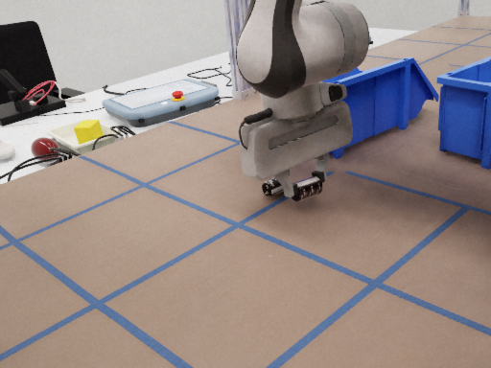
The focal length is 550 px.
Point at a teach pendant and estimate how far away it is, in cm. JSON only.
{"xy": [147, 112], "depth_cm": 146.4}
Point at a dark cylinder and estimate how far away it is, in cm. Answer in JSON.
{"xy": [307, 184], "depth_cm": 84.0}
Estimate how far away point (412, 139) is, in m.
1.063
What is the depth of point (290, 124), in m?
0.794
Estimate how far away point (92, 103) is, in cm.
174.9
